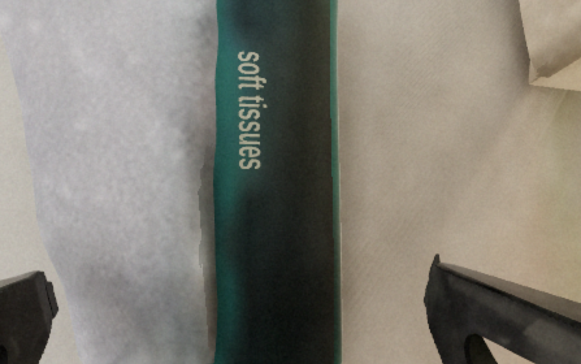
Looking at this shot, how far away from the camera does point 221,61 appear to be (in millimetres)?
108

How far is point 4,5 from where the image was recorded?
0.107 m

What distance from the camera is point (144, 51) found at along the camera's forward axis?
10.1cm

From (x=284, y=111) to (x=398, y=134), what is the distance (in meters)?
0.092

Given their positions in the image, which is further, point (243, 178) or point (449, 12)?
point (449, 12)

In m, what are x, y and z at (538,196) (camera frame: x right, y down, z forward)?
(0.112, 0.008, 0.185)

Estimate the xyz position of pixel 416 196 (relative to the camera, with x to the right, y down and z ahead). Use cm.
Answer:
(5.6, 0.8, 18.0)

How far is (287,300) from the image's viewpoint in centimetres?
10.0

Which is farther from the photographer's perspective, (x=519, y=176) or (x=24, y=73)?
(x=519, y=176)

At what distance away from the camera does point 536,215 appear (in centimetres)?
18.3

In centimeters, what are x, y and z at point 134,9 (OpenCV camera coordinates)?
(-4.2, -4.5, 10.4)

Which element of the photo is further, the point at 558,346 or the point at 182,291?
the point at 182,291

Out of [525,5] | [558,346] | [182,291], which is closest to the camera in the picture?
[558,346]

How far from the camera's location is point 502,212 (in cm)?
18.2

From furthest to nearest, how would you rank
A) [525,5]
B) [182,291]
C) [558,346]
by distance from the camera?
[525,5], [182,291], [558,346]

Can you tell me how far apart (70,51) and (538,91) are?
0.197 m

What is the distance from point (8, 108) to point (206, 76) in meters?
0.129

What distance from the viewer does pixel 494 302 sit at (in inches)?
2.73

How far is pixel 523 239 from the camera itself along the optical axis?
0.180m

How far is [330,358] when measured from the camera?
4.03 inches

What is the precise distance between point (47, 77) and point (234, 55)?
0.169ft

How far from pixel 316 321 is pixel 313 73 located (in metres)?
0.070

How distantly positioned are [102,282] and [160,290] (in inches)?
0.74
